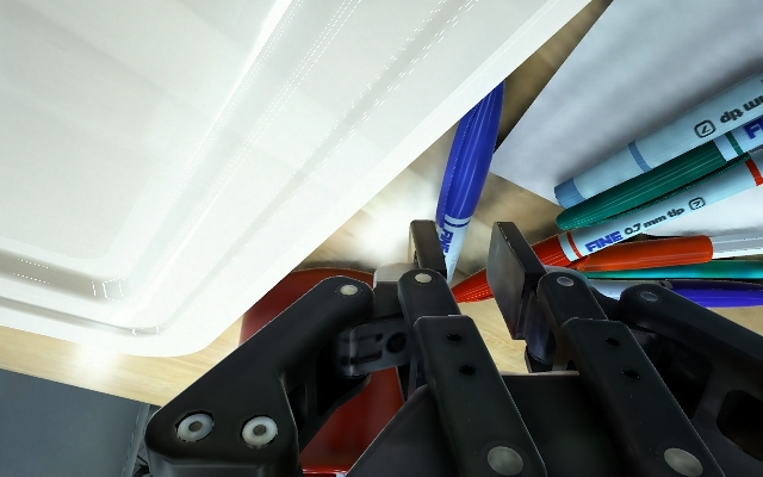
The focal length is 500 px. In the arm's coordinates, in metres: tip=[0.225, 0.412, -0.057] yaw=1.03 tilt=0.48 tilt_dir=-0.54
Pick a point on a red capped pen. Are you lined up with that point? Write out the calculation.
Red capped pen: pixel (720, 246)
Spot straight below the gripper: (456, 229)
Offset right in the picture: about 0.102 m
Offset up in the picture: about -0.010 m
Picture right, in the arm's axes = (cos(yaw), sin(yaw)) = (cos(1.03), sin(1.03)) = (0.515, 0.857)
Picture up, in the arm's axes = (-sin(yaw), cos(yaw)) = (-0.857, 0.515)
Move = offset right * picture right + offset up * picture up = 0.102 * (0.515, 0.857) + (-0.010) * (-0.857, 0.515) = (0.061, 0.082) m
Goal = tip + move = (0.225, 0.412) + (0.061, 0.082) = (0.286, 0.494) m
Length of the move = sqrt(0.061^2 + 0.082^2) = 0.102 m
Lined up (within 0.02 m)? 0.102 >= 0.02, so no
